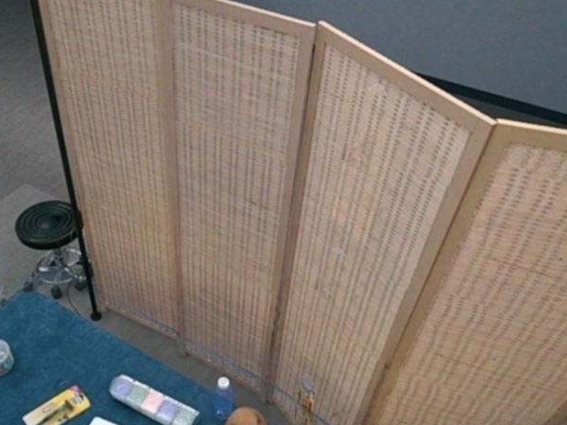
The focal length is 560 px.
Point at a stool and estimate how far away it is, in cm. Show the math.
Location: (43, 217)
Edge pixels: (37, 203), (57, 299)
Apparent size = sqrt((57 - 37)^2 + (299 - 203)^2) = 98 px
Actual size ≈ 51.1 cm
Depth = focal length * actual size / apparent size = 560 * 51.1 / 98 = 292.0 cm
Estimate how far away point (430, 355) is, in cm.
156.9
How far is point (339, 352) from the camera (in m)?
1.867
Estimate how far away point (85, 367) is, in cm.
182.8
